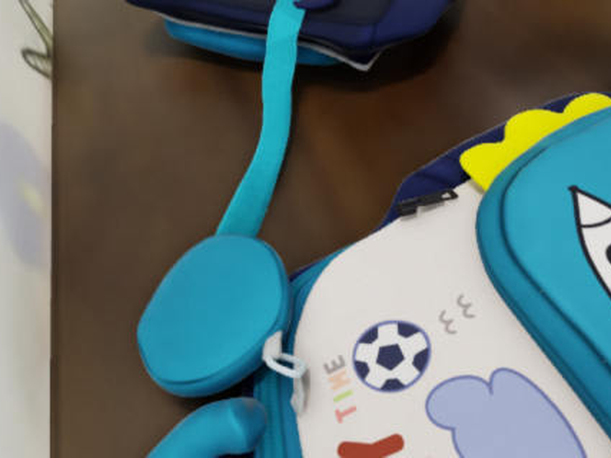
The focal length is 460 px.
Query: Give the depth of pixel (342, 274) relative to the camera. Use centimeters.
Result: About 22.2 cm
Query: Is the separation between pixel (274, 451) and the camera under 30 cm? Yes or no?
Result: Yes
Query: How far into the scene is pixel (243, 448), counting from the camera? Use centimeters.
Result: About 19.0 cm
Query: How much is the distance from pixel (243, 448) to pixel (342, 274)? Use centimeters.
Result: About 8.8 cm
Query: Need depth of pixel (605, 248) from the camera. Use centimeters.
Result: About 17.7 cm
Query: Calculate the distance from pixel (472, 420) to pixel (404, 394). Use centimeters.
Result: About 2.9 cm
